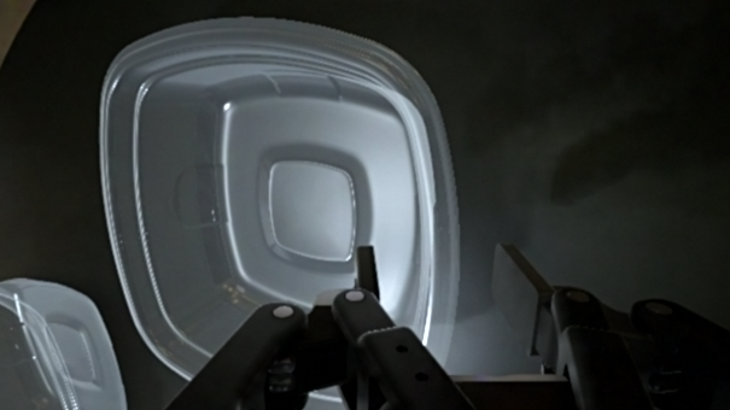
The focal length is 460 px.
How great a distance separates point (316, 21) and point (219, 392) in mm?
177

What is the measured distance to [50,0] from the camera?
11.39 inches

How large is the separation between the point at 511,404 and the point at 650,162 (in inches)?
5.05

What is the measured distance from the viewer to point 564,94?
0.182 metres

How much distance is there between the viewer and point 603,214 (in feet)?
0.614

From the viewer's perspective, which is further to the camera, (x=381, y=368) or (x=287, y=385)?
(x=287, y=385)

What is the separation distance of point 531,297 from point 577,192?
7.1 centimetres

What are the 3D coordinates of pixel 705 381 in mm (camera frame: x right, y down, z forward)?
(83, 43, 115)

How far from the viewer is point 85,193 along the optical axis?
0.326 meters

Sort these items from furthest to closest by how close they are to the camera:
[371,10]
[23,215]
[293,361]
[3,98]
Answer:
1. [23,215]
2. [3,98]
3. [371,10]
4. [293,361]

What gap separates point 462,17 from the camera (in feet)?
0.622

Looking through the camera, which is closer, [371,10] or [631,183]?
[631,183]

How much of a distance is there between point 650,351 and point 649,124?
0.092m

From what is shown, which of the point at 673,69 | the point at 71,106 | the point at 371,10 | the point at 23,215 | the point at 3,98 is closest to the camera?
the point at 673,69

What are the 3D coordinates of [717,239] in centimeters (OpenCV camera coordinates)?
(13.0, 1.3, 17.3)

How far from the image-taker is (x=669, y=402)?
12.1cm

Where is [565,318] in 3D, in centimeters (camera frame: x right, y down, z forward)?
(4.9, 2.8, 11.5)

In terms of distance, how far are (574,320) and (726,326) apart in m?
0.110

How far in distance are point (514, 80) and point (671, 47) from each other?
5.3 cm

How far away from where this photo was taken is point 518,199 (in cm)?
20.0

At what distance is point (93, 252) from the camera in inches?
13.39

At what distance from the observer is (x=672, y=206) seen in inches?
6.95

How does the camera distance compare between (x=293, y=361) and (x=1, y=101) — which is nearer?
(x=293, y=361)
